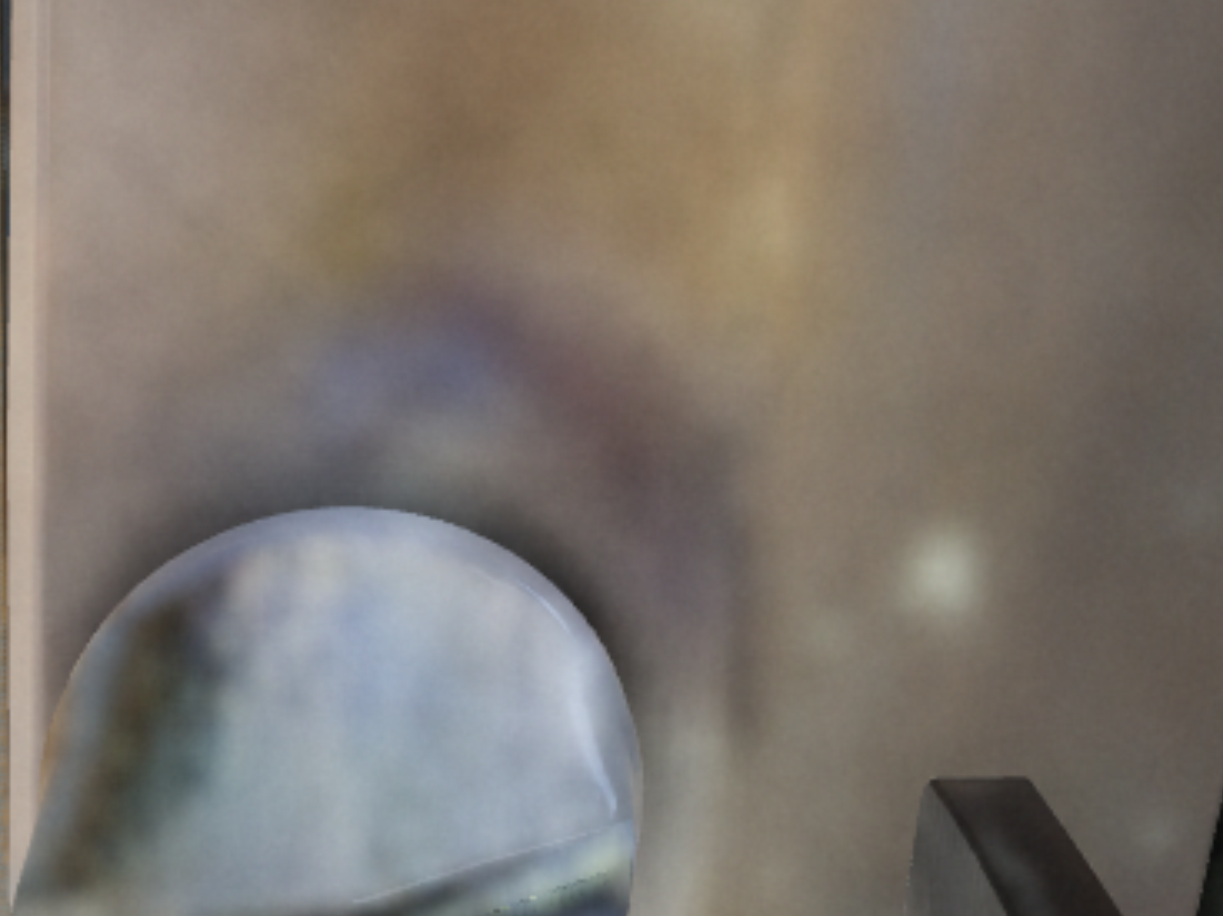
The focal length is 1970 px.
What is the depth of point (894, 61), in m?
0.144
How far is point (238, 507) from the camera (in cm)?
15.5
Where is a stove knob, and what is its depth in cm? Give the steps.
Location: (268, 717)
Edge pixels: (46, 735), (639, 840)
Size in pixels = √((639 - 46)² + (840 - 735)²) = 602 px
Actual size ≈ 4.5 cm
Distance from the camera = focal length · actual size / size in pixels = 1970 · 4.5 / 602 = 14.7 cm
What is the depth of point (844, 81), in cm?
14.4
